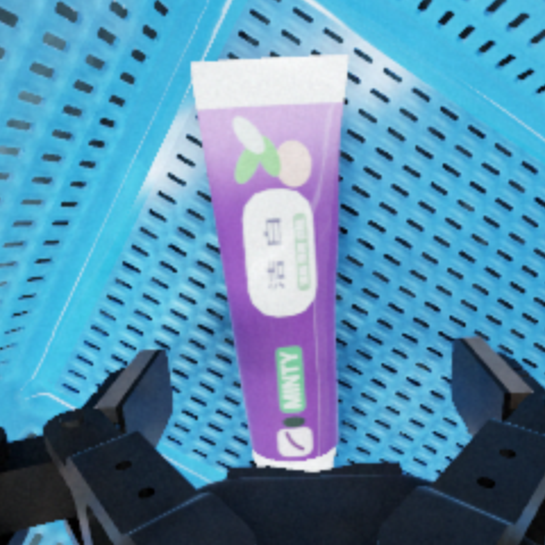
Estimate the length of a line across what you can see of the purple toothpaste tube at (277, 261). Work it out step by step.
Real size ≈ 13.7 cm
Endpoints: (268, 59), (287, 460)
Apparent size = √((287 − 268)² + (460 − 59)²) = 401 px
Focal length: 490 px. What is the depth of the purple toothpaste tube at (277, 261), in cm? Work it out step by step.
Distance from the camera = focal length × real size ÷ apparent size = 490 × 13.7 ÷ 401 = 16.7 cm
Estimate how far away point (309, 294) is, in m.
0.167
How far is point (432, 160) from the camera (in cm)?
17.7
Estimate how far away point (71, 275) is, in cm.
18.6
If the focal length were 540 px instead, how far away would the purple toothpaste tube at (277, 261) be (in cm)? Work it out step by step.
Distance from the camera = focal length × real size ÷ apparent size = 540 × 13.7 ÷ 401 = 18.4 cm
